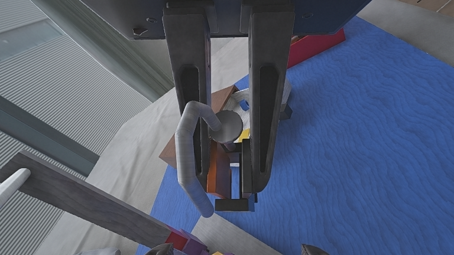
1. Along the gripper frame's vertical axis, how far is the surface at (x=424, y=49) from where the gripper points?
up: 16.2 cm
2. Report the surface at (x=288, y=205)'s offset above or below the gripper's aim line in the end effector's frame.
down: 3.8 cm
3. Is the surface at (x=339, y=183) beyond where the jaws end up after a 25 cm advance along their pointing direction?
no
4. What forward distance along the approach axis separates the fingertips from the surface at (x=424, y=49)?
21.9 cm
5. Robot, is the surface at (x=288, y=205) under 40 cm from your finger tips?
yes
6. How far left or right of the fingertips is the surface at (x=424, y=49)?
right: 26.0 cm
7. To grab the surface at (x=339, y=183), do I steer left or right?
right
